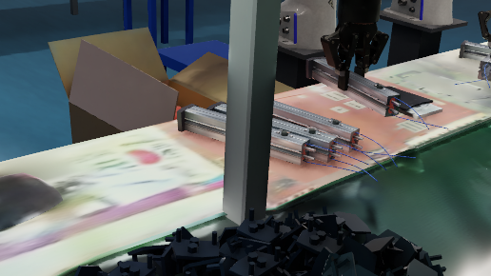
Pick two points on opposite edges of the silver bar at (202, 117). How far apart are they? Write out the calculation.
True size: about 4.4 cm
Edge pixels: (199, 133), (205, 108)
Apparent size = sqrt((205 - 199)^2 + (133 - 108)^2) = 26 px
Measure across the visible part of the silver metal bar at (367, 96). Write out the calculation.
True size: about 4.4 cm
Edge pixels: (363, 105), (374, 82)
Apparent size = sqrt((374 - 363)^2 + (105 - 82)^2) = 25 px
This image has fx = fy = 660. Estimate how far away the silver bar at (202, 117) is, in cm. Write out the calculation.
Distance from the camera = focal length * true size / apparent size = 660 * 4.4 / 26 = 111.7 cm
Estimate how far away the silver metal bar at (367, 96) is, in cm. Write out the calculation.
Distance from the camera = focal length * true size / apparent size = 660 * 4.4 / 25 = 116.2 cm
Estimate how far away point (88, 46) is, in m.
1.43
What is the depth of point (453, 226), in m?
0.92
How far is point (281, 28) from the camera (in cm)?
169.5
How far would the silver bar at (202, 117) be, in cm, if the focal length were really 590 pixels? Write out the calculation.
Distance from the camera = focal length * true size / apparent size = 590 * 4.4 / 26 = 99.8 cm
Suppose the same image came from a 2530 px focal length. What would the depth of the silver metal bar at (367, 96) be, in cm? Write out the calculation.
Distance from the camera = focal length * true size / apparent size = 2530 * 4.4 / 25 = 445.3 cm
